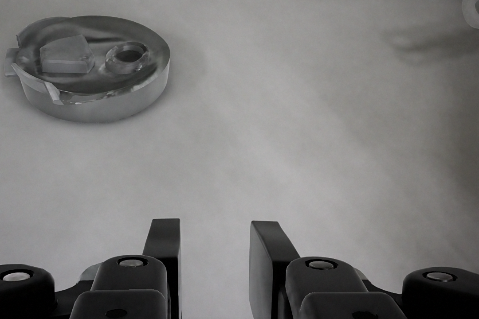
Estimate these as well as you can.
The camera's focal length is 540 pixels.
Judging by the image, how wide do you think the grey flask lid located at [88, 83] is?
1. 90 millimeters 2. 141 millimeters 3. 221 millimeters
1.
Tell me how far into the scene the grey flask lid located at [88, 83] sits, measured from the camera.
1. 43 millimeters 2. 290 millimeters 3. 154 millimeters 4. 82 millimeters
2.
